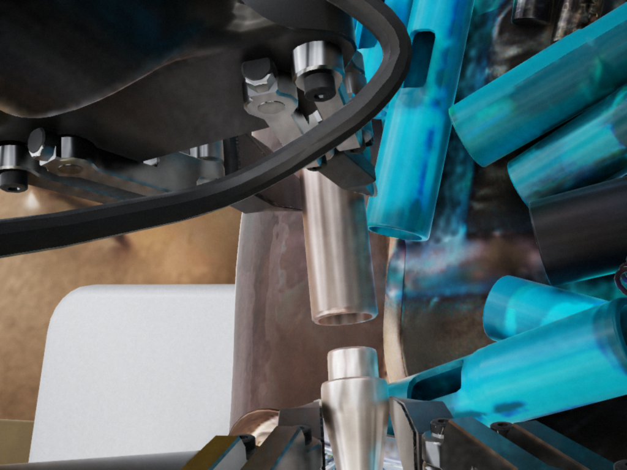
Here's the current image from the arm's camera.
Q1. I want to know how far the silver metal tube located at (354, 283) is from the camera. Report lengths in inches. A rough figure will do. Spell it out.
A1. Nine inches.

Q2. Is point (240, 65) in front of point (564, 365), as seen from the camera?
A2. Yes.

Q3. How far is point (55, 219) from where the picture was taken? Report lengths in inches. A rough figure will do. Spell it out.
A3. Four inches.

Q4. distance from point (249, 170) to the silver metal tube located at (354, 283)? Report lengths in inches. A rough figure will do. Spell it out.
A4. Four inches.

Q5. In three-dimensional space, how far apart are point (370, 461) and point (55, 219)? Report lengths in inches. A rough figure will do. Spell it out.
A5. Six inches.

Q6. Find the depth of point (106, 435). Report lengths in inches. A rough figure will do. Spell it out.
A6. Thirty-two inches.

